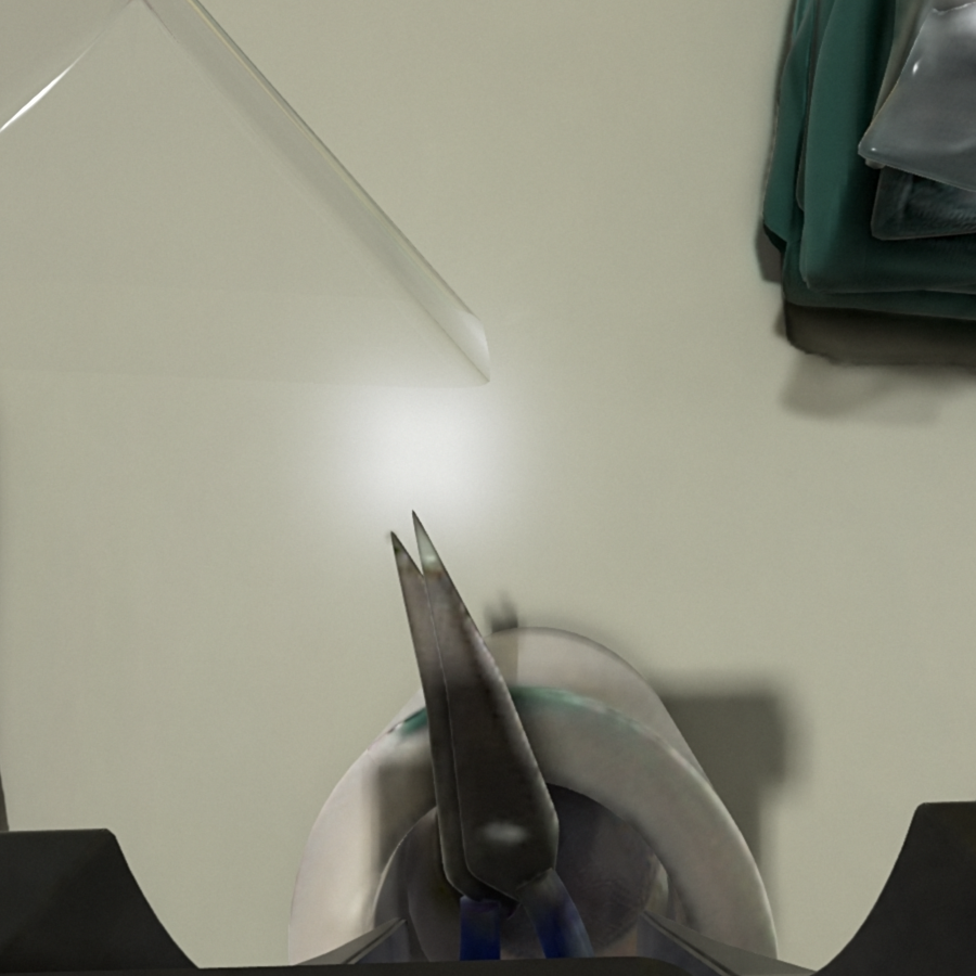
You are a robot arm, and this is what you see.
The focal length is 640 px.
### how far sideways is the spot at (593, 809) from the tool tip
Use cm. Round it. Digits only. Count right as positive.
+2

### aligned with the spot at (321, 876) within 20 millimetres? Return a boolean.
false

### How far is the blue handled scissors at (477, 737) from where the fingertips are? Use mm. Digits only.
43

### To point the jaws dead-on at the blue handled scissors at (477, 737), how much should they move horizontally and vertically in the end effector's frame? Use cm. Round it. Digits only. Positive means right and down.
-1, -4

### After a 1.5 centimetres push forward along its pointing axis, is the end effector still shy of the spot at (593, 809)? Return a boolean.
true

